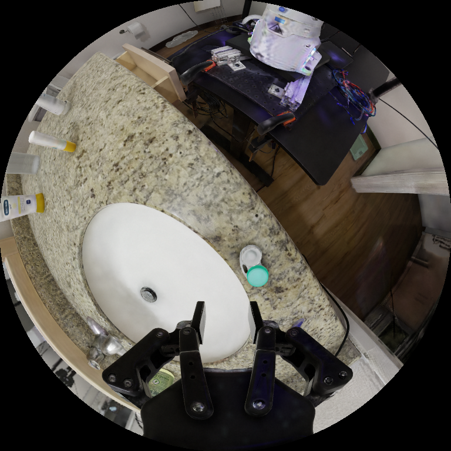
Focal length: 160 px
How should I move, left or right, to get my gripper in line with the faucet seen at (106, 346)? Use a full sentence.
The side of the gripper that the faucet seen at (106, 346) is on is the left.
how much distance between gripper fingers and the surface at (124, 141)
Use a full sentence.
The straight-line distance between the gripper tips and the surface at (124, 141) is 28.1 centimeters.
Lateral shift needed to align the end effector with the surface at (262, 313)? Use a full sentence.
With respect to the gripper tips, the lateral displacement of the surface at (262, 313) is 6.3 centimeters to the right.
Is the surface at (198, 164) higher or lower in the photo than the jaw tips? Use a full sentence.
In the photo, the surface at (198, 164) appears higher than the jaw tips.
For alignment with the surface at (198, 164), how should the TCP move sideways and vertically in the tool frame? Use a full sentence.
The end effector points straight at the surface at (198, 164) after shifting 3.8 centimeters to the left and 15.2 centimeters up.
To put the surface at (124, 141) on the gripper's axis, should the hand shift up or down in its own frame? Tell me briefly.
Go up.
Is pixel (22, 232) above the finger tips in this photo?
Yes.
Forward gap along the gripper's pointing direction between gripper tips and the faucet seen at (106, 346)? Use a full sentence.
The forward distance from the fingertips along the gripper's axis to the faucet seen at (106, 346) is 1.7 centimeters.
